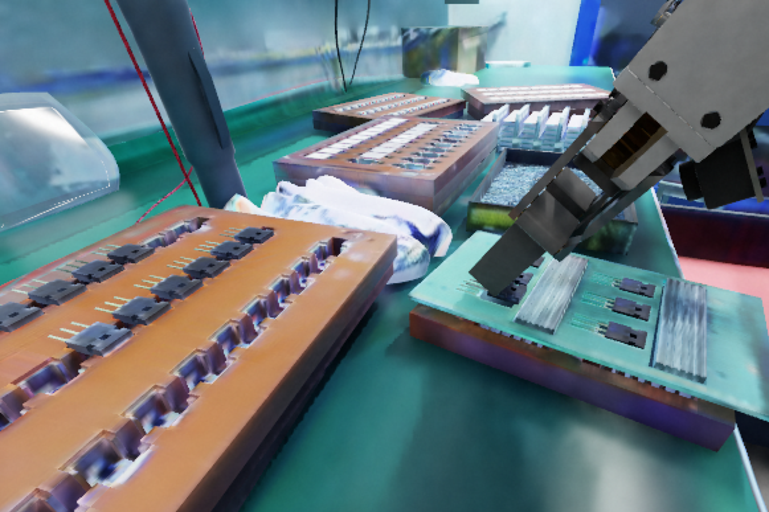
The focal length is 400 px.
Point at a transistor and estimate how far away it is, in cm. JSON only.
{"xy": [135, 314], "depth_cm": 19.8}
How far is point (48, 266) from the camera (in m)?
0.240
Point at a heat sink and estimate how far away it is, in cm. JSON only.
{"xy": [675, 311], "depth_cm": 24.1}
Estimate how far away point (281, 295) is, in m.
0.238
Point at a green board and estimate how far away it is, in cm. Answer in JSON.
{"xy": [737, 357], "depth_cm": 21.2}
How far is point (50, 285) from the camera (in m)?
0.218
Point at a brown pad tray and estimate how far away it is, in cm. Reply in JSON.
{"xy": [409, 175], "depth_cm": 38.7}
